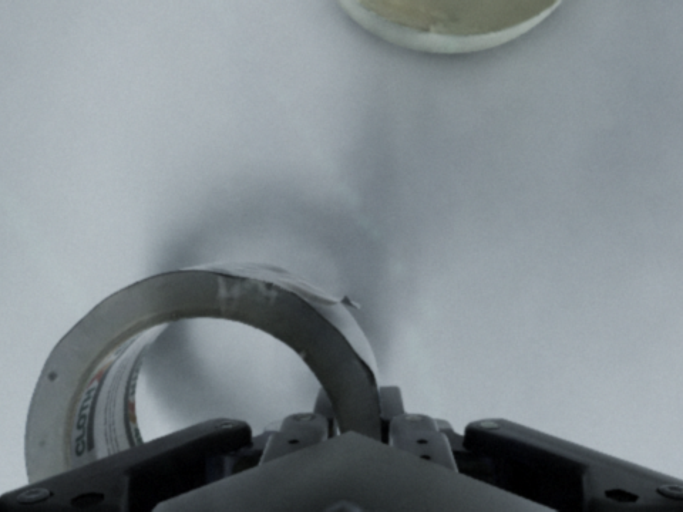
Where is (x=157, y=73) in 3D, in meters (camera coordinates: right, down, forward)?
(-0.072, -0.072, 0.244)

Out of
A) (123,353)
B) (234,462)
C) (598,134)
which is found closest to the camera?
(234,462)

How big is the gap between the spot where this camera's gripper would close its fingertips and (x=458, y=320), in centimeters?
6.8

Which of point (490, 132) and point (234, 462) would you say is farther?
point (490, 132)

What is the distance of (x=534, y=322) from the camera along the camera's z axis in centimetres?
24.6

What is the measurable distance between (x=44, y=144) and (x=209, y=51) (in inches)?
2.97

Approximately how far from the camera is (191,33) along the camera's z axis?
24.3 cm

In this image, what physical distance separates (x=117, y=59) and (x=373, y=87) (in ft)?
0.332

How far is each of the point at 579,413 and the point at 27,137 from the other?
249mm

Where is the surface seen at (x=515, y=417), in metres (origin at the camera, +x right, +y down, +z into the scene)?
(0.072, 0.066, 0.249)

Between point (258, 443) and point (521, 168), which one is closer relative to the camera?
point (258, 443)

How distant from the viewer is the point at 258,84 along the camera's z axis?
0.243m

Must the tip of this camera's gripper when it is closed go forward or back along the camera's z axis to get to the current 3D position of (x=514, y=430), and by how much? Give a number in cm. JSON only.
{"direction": "back", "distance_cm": 5.5}

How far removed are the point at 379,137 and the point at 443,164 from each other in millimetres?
28

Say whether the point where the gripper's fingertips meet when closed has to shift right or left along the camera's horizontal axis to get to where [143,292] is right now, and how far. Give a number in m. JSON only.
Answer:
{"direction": "left", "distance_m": 0.062}

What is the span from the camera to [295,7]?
0.240 metres

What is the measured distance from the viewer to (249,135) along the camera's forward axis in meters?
0.245

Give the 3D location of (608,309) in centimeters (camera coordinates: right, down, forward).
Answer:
(10.8, 2.2, 24.4)

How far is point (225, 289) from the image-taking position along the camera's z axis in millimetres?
173

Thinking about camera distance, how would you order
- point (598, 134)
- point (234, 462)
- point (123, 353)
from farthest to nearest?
point (598, 134)
point (123, 353)
point (234, 462)

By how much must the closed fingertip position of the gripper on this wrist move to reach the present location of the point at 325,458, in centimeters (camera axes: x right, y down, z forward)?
(-0.8, -3.2, -13.7)

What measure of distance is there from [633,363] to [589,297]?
0.033 m

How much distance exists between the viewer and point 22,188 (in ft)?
0.821

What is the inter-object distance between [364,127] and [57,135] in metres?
0.122

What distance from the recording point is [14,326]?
0.255 metres

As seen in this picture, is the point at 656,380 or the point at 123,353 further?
the point at 656,380

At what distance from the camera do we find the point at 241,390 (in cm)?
25.3
